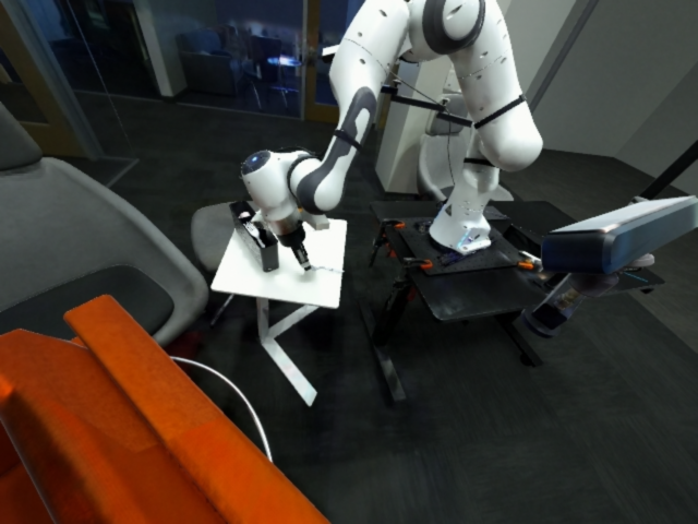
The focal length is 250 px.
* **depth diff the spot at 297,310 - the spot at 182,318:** 0.573 m.
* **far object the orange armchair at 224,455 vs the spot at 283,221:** The spot at 283,221.
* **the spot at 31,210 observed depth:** 0.873 m.
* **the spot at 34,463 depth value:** 0.344 m.
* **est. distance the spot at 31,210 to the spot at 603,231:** 1.460 m.
